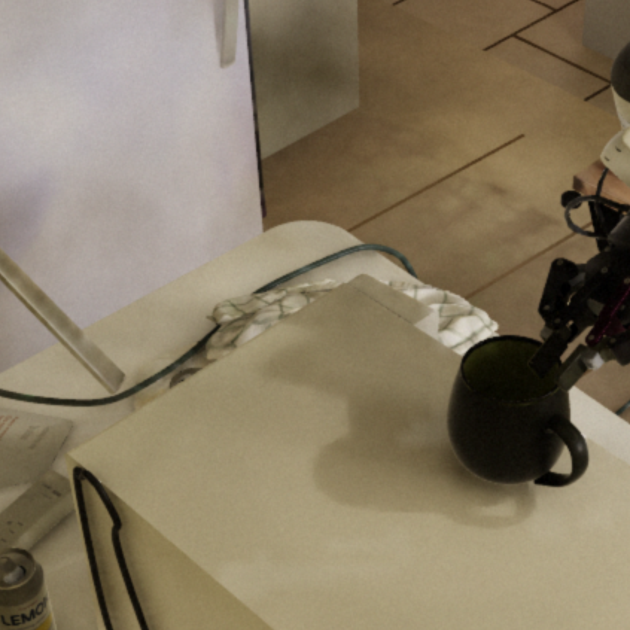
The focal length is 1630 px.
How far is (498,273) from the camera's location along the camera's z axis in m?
3.333

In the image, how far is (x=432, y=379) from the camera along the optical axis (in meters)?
1.541

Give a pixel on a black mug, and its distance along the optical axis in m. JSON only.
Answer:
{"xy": [495, 410], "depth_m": 1.356}

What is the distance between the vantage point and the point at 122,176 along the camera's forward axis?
9.259ft

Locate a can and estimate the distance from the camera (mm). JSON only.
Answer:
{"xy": [33, 624], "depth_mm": 1641}

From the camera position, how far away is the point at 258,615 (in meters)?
1.328

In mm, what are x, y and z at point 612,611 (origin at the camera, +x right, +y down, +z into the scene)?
(240, 240, 1323)

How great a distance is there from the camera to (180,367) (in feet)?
6.630

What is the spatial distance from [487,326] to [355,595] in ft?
2.505

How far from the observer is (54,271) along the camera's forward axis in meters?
2.825

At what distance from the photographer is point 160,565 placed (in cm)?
143.8

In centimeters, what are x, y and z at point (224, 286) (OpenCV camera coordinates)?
(-12.0, -3.7, 214.7)

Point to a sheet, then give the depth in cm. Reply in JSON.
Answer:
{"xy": [30, 441], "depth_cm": 193.3}

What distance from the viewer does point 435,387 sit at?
1.532 metres

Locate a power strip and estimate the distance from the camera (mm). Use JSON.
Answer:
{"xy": [23, 522], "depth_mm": 1798}
